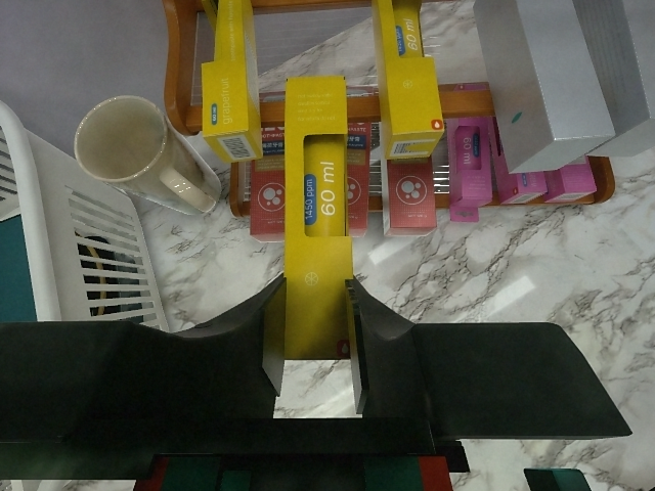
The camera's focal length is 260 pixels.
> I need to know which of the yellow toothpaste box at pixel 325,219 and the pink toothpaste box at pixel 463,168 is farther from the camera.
the pink toothpaste box
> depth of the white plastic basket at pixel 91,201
approximately 33.1 cm
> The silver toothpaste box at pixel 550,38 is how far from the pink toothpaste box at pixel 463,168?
approximately 15.9 cm
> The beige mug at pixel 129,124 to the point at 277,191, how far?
approximately 17.8 cm
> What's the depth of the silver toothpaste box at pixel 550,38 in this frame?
approximately 17.5 cm
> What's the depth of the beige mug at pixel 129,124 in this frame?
approximately 28.7 cm
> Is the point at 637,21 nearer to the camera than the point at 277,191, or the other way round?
the point at 637,21
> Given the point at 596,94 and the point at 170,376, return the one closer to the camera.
the point at 170,376
